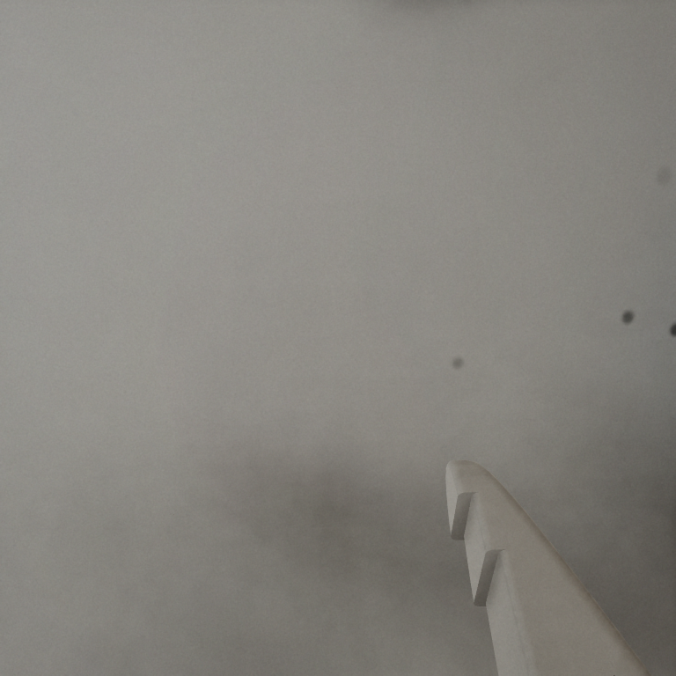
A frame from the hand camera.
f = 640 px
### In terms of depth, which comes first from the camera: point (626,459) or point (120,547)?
Point (120,547).

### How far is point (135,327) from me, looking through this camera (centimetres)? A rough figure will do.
17cm.

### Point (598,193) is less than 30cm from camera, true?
Yes.

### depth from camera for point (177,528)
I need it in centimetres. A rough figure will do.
18cm.

